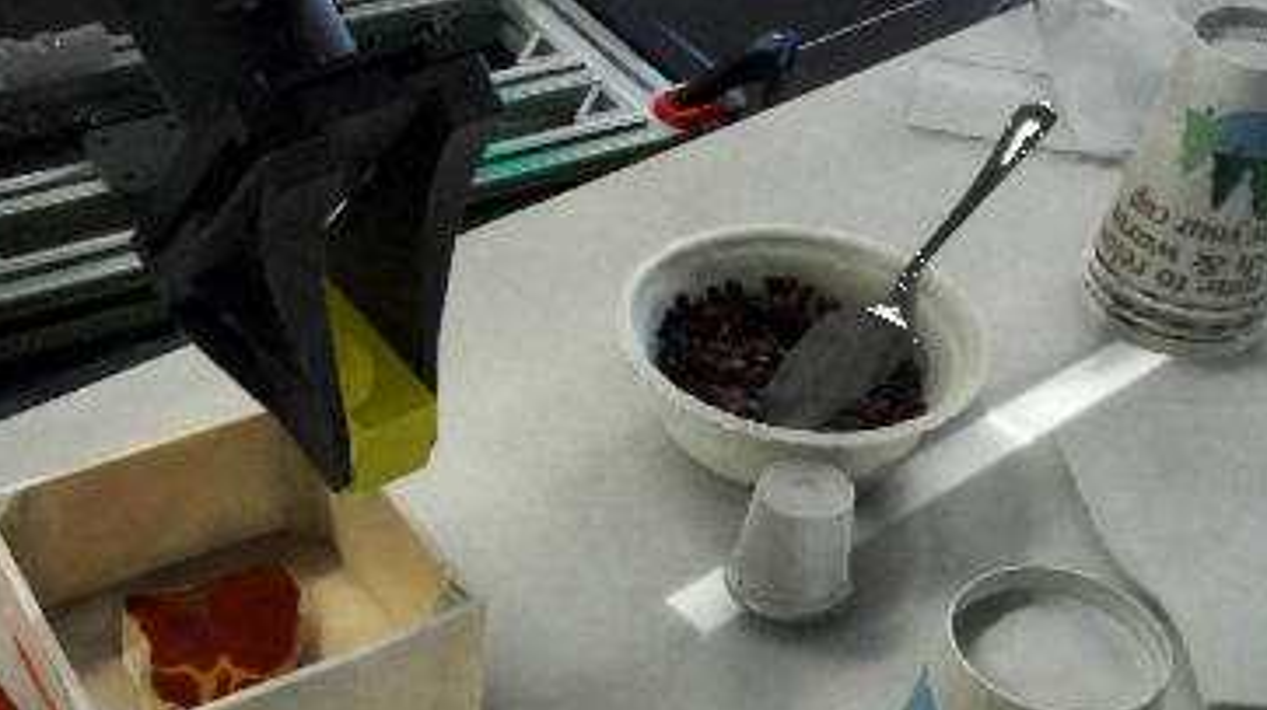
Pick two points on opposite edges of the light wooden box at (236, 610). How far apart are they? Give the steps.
Real size ≈ 15.1 cm
Endpoints: (25, 695), (429, 533)
Apparent size = √((429 − 25)² + (695 − 533)²) = 435 px
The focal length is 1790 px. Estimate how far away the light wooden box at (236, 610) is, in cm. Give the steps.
Distance from the camera = focal length × real size / apparent size = 1790 × 15.1 / 435 = 62.1 cm
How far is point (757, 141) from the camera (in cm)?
95.1
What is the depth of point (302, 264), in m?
0.501
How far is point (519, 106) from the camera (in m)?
1.085
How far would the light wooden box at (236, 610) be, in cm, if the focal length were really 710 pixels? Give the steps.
Distance from the camera = focal length × real size / apparent size = 710 × 15.1 / 435 = 24.6 cm
